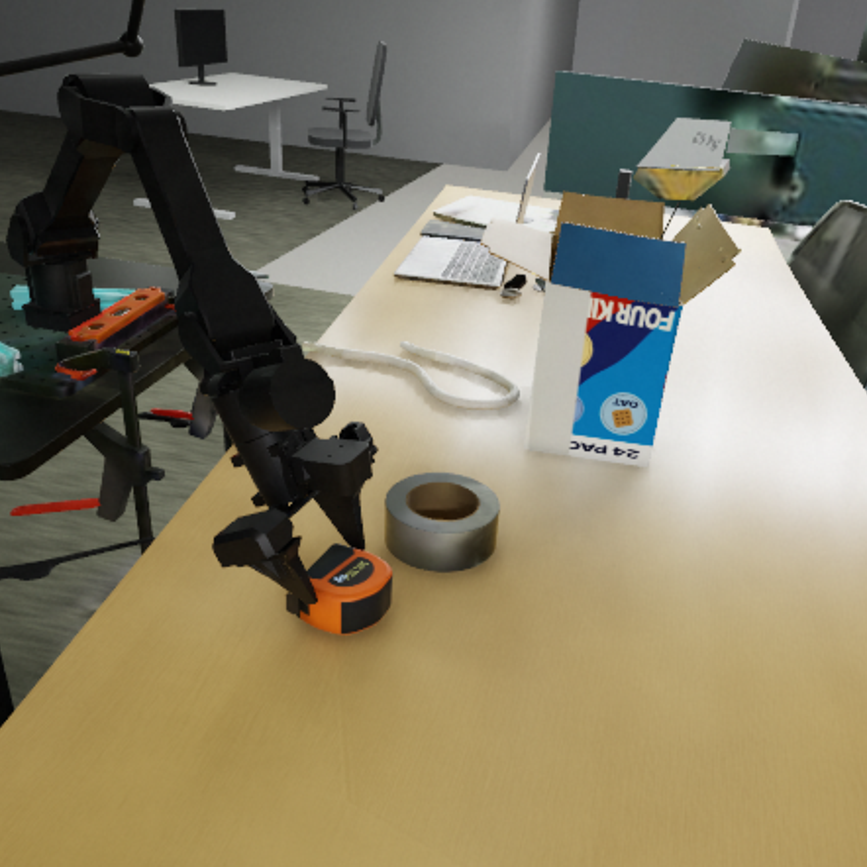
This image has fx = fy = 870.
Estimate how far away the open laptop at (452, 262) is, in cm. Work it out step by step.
Real span ≈ 21.7 cm
Endpoints: (406, 257), (507, 269)
Apparent span = sqrt((507 - 406)^2 + (269 - 257)^2) = 102 px
Distance from the camera = focal length * real span / apparent span = 870 * 21.7 / 102 = 185.1 cm
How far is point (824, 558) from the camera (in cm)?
100.3
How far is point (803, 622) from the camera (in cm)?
89.3
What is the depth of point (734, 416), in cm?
132.4
